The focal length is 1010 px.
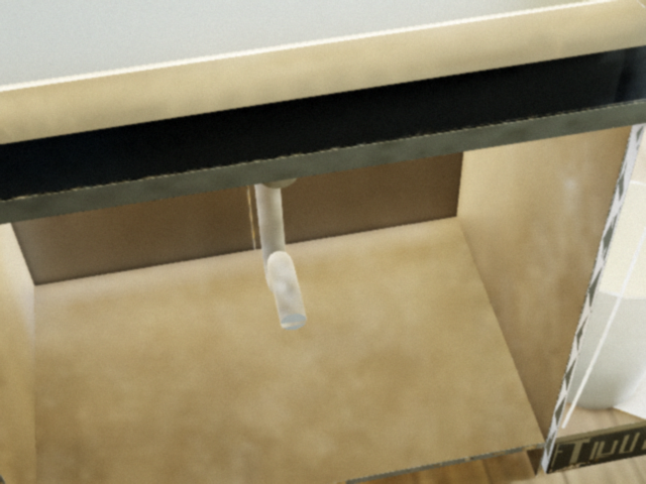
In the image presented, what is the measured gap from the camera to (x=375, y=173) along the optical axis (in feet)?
6.119

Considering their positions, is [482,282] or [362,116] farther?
[482,282]

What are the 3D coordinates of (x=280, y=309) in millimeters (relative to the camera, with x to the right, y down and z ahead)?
(-55, 86, 1284)

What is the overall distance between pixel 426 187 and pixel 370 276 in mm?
202

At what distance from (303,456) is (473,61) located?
2.793 ft

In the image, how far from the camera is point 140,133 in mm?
1004

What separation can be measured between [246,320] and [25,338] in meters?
0.388

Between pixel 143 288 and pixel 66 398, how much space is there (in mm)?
263

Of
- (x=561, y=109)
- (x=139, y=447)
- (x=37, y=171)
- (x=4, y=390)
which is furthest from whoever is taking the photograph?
(x=139, y=447)

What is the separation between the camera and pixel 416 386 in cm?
173.3

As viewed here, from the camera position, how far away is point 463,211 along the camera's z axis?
6.345ft

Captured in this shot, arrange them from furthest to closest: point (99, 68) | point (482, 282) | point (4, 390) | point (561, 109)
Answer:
1. point (482, 282)
2. point (4, 390)
3. point (561, 109)
4. point (99, 68)

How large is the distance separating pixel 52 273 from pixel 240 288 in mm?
355

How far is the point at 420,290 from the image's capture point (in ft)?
6.144

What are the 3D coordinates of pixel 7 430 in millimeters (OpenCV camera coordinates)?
(-468, 279, 1493)

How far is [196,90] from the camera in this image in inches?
38.17

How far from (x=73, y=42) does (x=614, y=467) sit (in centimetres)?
125.7

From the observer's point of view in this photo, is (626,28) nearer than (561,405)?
Yes

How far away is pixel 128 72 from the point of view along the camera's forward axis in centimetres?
93.8

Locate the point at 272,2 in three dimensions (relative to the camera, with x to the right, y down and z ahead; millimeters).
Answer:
(-46, -218, 916)

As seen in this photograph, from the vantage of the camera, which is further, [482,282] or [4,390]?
[482,282]

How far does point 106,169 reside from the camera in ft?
3.380

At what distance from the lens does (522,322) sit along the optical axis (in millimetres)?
1673
